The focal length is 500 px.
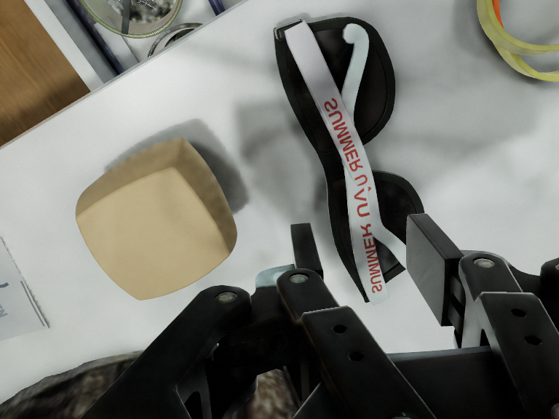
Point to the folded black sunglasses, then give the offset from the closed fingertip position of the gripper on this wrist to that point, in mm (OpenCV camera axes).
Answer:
[370, 228], offset (15, -3, 56)

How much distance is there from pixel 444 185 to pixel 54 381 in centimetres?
23.6

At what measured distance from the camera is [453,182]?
0.844 ft

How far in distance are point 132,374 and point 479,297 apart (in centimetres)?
7.3

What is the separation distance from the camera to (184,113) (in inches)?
9.02

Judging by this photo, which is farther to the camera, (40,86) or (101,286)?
(40,86)

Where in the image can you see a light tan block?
(140, 234)

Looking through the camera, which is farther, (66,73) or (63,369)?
(66,73)

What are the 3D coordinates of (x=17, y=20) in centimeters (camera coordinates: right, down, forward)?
(-46.1, -33.4, 87.9)

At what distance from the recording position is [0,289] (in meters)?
0.254

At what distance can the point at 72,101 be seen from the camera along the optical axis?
0.943 metres

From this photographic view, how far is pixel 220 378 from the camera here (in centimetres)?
12.4

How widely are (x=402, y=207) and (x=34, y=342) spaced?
21.0cm

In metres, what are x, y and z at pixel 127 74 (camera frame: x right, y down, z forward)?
(-0.067, -0.060, 0.220)

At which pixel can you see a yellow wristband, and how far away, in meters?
[512,43], 0.208 meters

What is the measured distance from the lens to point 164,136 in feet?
0.763

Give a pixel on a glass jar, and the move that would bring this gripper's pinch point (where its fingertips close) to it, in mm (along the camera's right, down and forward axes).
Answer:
(102, 17), offset (-164, -160, 213)

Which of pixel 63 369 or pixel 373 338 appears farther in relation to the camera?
pixel 63 369

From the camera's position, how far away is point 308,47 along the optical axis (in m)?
0.201

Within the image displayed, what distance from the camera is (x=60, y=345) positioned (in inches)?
10.75

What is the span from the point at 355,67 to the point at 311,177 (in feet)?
0.195
